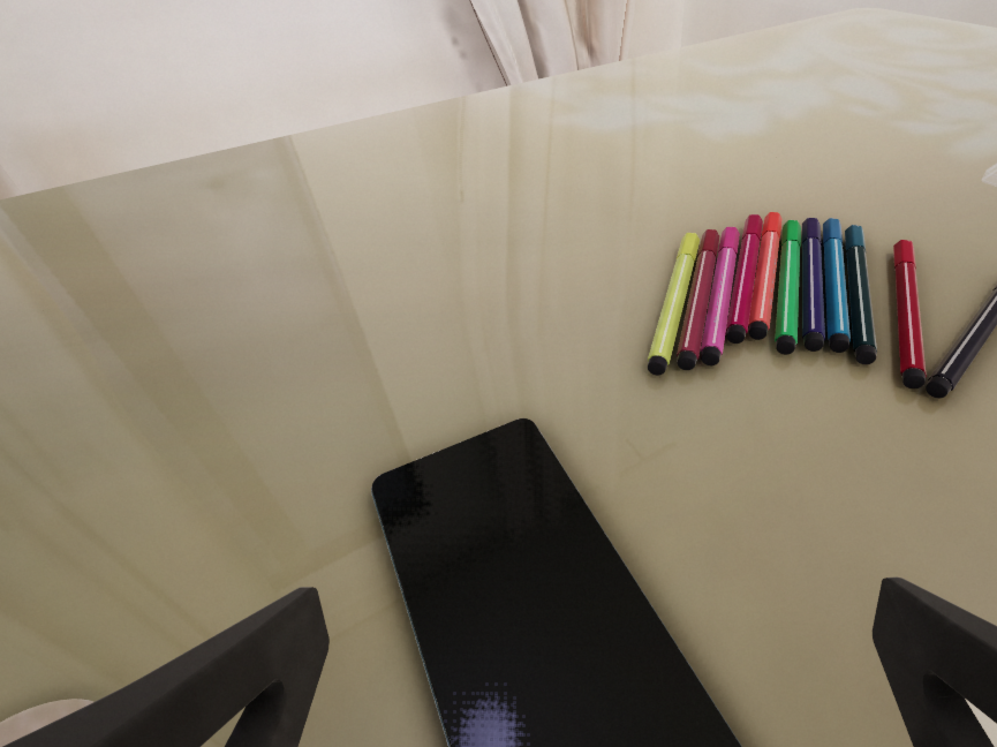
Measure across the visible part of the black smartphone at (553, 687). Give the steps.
Physical size ≈ 7.5 cm
Endpoints: (441, 722), (679, 649)
Size in the image = sqrt((679 - 441)^2 + (722 - 649)^2) = 249 px
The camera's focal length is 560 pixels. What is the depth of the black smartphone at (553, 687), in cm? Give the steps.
Depth = focal length * physical size / size in the image = 560 * 7.5 / 249 = 16.9 cm
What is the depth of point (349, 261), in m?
0.375
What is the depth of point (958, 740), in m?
0.081
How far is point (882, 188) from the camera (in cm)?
42.7
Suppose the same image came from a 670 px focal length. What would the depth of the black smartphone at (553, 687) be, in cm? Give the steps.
Depth = focal length * physical size / size in the image = 670 * 7.5 / 249 = 20.2 cm
